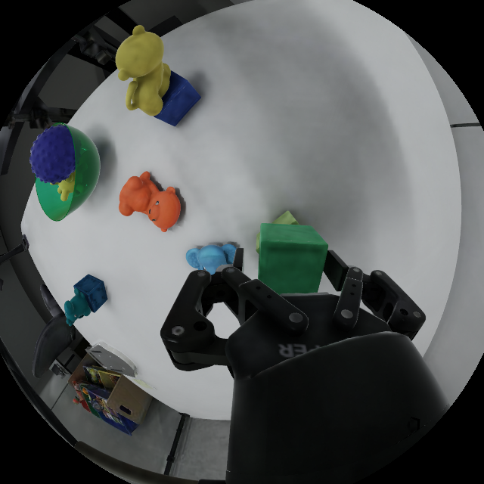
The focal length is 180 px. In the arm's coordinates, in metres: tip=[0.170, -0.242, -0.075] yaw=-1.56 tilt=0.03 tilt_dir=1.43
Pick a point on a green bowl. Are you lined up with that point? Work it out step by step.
Green bowl: at (85, 181)
Spot straight below the gripper: (281, 244)
Gap right in the picture: about -0.256 m
Gap up in the picture: about 0.082 m
Picture right, in the arm's axes = (cos(yaw), sin(yaw)) = (cos(-1.56), sin(-1.56)) = (0.011, -1.000)
Picture up, in the arm's axes = (-sin(yaw), cos(yaw)) = (1.000, 0.011)
Move = gap right * picture right + gap up * picture up = -0.256 * (0.011, -1.000) + 0.082 * (1.000, 0.011) = (0.079, 0.257) m
New position = tip + move = (0.170, -0.242) + (0.079, 0.257) = (0.249, 0.015) m
Length of the move = sqrt(0.079^2 + 0.257^2) = 0.269 m
Lined up (within 0.02 m)? 0.269 >= 0.02, so no
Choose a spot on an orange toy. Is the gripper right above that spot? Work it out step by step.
Orange toy: at (159, 203)
Spot straight below the gripper: (281, 244)
Gap right in the picture: about -0.147 m
Gap up in the picture: about 0.041 m
Picture right, in the arm's axes = (cos(yaw), sin(yaw)) = (cos(-1.56), sin(-1.56)) = (0.011, -1.000)
Picture up, in the arm's axes = (-sin(yaw), cos(yaw)) = (1.000, 0.011)
Move = gap right * picture right + gap up * picture up = -0.147 * (0.011, -1.000) + 0.041 * (1.000, 0.011) = (0.039, 0.147) m
New position = tip + move = (0.170, -0.242) + (0.039, 0.147) = (0.209, -0.095) m
Length of the move = sqrt(0.039^2 + 0.147^2) = 0.152 m
Lined up (within 0.02 m)? 0.152 >= 0.02, so no
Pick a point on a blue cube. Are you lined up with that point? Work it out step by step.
Blue cube: at (176, 95)
Spot straight below the gripper: (281, 244)
Gap right in the picture: about -0.116 m
Gap up in the picture: about 0.167 m
Picture right, in the arm's axes = (cos(yaw), sin(yaw)) = (cos(-1.56), sin(-1.56)) = (0.011, -1.000)
Picture up, in the arm's axes = (-sin(yaw), cos(yaw)) = (1.000, 0.011)
Move = gap right * picture right + gap up * picture up = -0.116 * (0.011, -1.000) + 0.167 * (1.000, 0.011) = (0.166, 0.118) m
New position = tip + move = (0.170, -0.242) + (0.166, 0.118) = (0.336, -0.124) m
Length of the move = sqrt(0.166^2 + 0.118^2) = 0.204 m
Lined up (within 0.02 m)? 0.204 >= 0.02, so no
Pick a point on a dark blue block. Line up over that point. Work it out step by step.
Dark blue block: at (93, 286)
Spot straight below the gripper: (281, 244)
Gap right in the picture: about -0.353 m
Gap up in the picture: about -0.123 m
Picture right, in the arm's axes = (cos(yaw), sin(yaw)) = (cos(-1.56), sin(-1.56)) = (0.011, -1.000)
Picture up, in the arm's axes = (-sin(yaw), cos(yaw)) = (1.000, 0.011)
Move = gap right * picture right + gap up * picture up = -0.353 * (0.011, -1.000) + (-0.123) * (1.000, 0.011) = (-0.127, 0.352) m
New position = tip + move = (0.170, -0.242) + (-0.127, 0.352) = (0.043, 0.110) m
Length of the move = sqrt((-0.127)^2 + 0.352^2) = 0.374 m
Lined up to begin with (within 0.02 m)? 0.374 >= 0.02, so no
